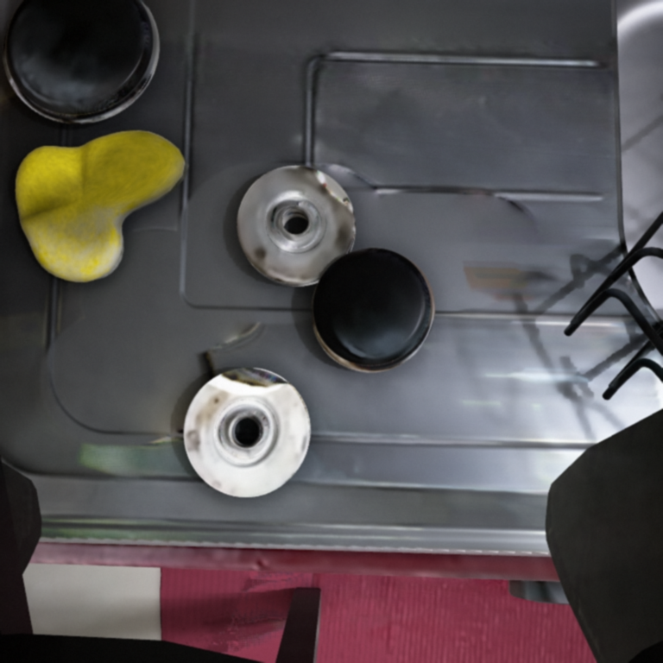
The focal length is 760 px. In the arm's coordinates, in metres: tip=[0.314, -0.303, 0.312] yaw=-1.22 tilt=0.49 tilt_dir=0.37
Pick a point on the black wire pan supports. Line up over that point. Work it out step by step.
Black wire pan supports: pixel (633, 311)
Where the gripper would land: (323, 433)
Error right in the picture ≈ 0.149 m
Error up in the picture ≈ 0.059 m
Picture right, in the arm's axes = (cos(yaw), sin(yaw)) = (cos(-1.22), sin(-1.22)) = (0.344, -0.939)
Picture up, in the arm's axes = (-sin(yaw), cos(yaw)) = (0.939, 0.344)
Move = error right × picture right + error up × picture up = 0.149 × (0.344, -0.939) + 0.059 × (0.939, 0.344) = (0.107, -0.120) m
New position = tip + move = (0.314, -0.303) + (0.107, -0.120) = (0.421, -0.423) m
Length of the move = √(0.107² + (-0.120)²) = 0.161 m
Lined up to begin with (within 0.02 m)? 0.161 ≥ 0.02, so no
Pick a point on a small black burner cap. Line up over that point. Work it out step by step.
Small black burner cap: pixel (380, 306)
Where the gripper would land: (323, 433)
Error right in the picture ≈ 0.031 m
Error up in the picture ≈ 0.068 m
Picture right, in the arm's axes = (cos(yaw), sin(yaw)) = (cos(-1.22), sin(-1.22)) = (0.344, -0.939)
Picture up, in the arm's axes = (-sin(yaw), cos(yaw)) = (0.939, 0.344)
Move = error right × picture right + error up × picture up = 0.031 × (0.344, -0.939) + 0.068 × (0.939, 0.344) = (0.075, -0.006) m
New position = tip + move = (0.314, -0.303) + (0.075, -0.006) = (0.389, -0.309) m
Length of the move = √(0.075² + (-0.006)²) = 0.075 m
Lined up to begin with (within 0.02 m)? 0.075 ≥ 0.02, so no
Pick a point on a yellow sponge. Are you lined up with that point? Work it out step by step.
Yellow sponge: pixel (50, 199)
Where the gripper would land: (323, 433)
Error right in the picture ≈ -0.155 m
Error up in the picture ≈ 0.131 m
Picture right, in the arm's axes = (cos(yaw), sin(yaw)) = (cos(-1.22), sin(-1.22)) = (0.344, -0.939)
Picture up, in the arm's axes = (-sin(yaw), cos(yaw)) = (0.939, 0.344)
Move = error right × picture right + error up × picture up = -0.155 × (0.344, -0.939) + 0.131 × (0.939, 0.344) = (0.070, 0.191) m
New position = tip + move = (0.314, -0.303) + (0.070, 0.191) = (0.384, -0.112) m
Length of the move = √(0.070² + 0.191²) = 0.203 m
Lined up (within 0.02 m)? 0.203 ≥ 0.02, so no
